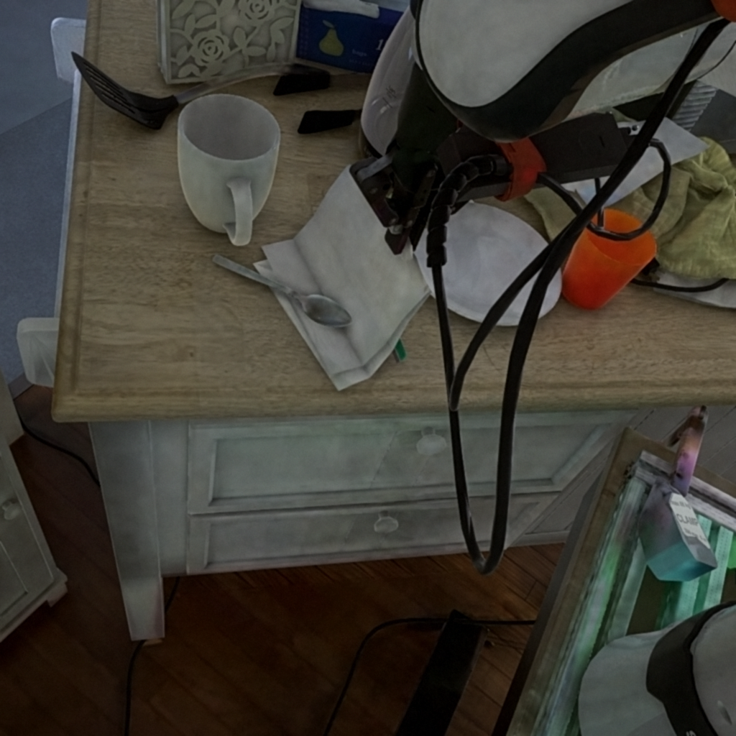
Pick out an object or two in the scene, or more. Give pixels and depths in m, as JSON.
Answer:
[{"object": "white patterned napkin holder", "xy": [279, 24], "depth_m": 0.863}, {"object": "white cup", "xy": [244, 141], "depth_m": 0.750}, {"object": "black slotted spatula", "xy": [158, 108], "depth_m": 0.837}]

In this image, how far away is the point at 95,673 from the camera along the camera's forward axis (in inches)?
52.56

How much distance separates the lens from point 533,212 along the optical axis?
88.3 centimetres

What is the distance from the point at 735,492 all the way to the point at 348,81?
658mm

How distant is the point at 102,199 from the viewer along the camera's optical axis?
75.2cm

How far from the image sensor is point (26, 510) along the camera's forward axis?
1076mm

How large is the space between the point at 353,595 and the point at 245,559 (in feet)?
1.714

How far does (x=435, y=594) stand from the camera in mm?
1543

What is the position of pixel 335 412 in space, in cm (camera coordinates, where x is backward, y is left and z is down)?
(-68.5, 3.0, 4.1)

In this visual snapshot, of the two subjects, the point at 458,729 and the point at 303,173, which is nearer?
the point at 303,173

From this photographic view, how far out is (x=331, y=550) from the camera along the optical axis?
1065 millimetres

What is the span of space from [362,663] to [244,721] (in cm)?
24.1

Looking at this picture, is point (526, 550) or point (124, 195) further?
point (526, 550)

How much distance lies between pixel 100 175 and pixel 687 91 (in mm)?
659

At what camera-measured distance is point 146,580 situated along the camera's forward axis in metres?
1.064

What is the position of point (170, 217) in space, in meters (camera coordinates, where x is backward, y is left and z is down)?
(-0.758, 0.200, -0.153)

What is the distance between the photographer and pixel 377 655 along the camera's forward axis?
1454 millimetres

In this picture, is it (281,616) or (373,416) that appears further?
(281,616)
